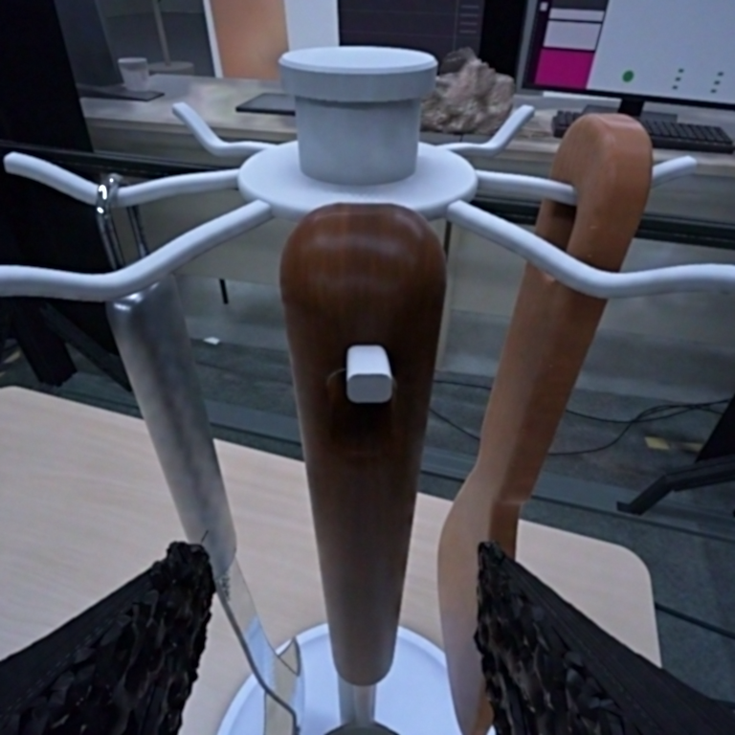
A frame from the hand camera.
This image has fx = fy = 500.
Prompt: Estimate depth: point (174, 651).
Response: 8.0 cm

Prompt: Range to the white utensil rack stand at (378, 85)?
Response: 6.8 cm

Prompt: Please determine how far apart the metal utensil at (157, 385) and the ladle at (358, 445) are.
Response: 6.1 cm

